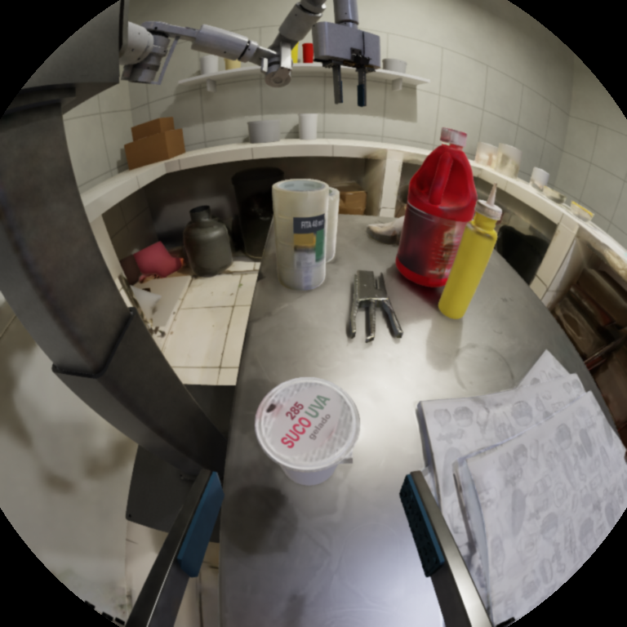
The yellow squeeze bottle seen at (453, 291) is how far from the camera? Answer in a sentence.
The photo places the yellow squeeze bottle seen at (453, 291) at a depth of 37.7 cm.

How far does the sealed drink cup seen at (315, 441) lie from the point of view of this shot? Answer in a sentence.
The depth at the sealed drink cup seen at (315, 441) is 15.8 cm.

hey which is further back, the white nozzle cap seen at (491, 213) or pixel (68, 270)
Answer in a sentence.
Of the two, the white nozzle cap seen at (491, 213) and pixel (68, 270), the farther is the white nozzle cap seen at (491, 213).

